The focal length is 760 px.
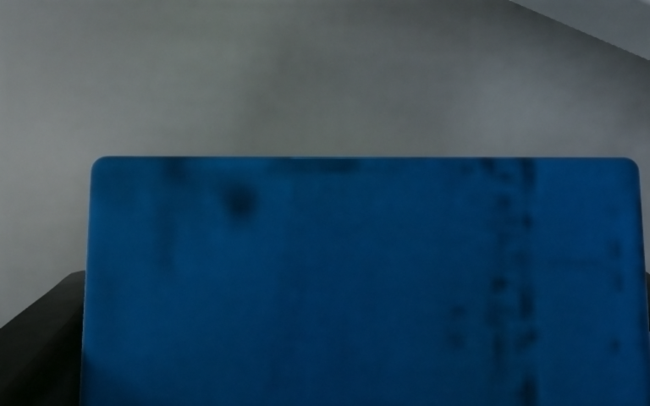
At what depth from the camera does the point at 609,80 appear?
165mm

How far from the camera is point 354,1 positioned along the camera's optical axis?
17.0cm

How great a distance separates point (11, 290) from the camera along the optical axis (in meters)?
0.155

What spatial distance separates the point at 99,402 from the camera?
6.2 centimetres

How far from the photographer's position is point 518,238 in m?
0.065

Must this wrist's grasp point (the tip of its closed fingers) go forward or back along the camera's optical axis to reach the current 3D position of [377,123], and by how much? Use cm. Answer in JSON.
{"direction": "forward", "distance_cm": 7.9}

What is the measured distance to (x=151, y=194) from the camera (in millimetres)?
65

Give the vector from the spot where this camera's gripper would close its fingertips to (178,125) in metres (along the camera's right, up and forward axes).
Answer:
(-0.035, 0.032, 0.080)

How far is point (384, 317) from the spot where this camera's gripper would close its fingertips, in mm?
21

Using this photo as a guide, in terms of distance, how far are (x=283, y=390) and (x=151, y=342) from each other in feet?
0.038

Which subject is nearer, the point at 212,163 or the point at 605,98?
the point at 212,163

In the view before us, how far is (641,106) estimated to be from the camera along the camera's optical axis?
163 mm

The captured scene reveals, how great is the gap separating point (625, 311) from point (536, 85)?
10.9cm

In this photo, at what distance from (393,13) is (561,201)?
113 millimetres

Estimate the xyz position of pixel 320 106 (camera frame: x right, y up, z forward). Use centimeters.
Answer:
(-0.1, 2.1, 16.4)

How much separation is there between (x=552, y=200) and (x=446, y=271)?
0.036 feet

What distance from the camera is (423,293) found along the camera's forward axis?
64 millimetres

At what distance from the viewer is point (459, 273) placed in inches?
2.52

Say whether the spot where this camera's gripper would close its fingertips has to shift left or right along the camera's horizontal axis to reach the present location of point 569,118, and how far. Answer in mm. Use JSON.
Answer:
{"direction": "right", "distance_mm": 49}

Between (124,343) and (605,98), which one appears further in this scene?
(605,98)

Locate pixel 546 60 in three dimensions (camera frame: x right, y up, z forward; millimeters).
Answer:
(48, 31, 166)

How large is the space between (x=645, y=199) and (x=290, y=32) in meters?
0.084

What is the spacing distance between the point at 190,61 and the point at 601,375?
125 mm

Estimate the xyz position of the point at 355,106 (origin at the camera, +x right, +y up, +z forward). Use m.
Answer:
(0.007, 0.021, 0.164)
